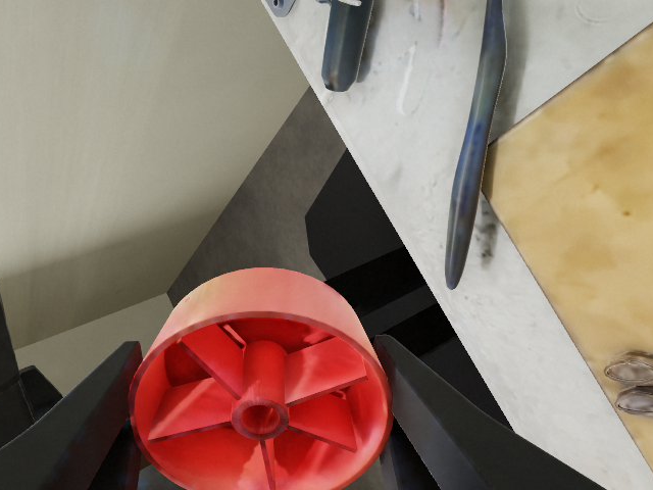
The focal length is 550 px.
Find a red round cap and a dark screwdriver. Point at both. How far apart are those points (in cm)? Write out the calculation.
Red round cap: pixel (217, 373), depth ~ 9.4 cm
Dark screwdriver: pixel (341, 66), depth ~ 28.7 cm
Difference across the image ~ 12.5 cm
Depth difference = 28.7 - 9.4 = 19.3 cm
Total distance = sqrt(difference across the image**2 + depth difference**2) = sqrt(12.5**2 + 19.3**2) = 23.0 cm
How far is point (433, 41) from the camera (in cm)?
25.9
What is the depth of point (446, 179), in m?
0.28
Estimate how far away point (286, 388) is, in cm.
10.0
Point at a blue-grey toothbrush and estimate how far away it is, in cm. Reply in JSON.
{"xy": [488, 74], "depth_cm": 22.2}
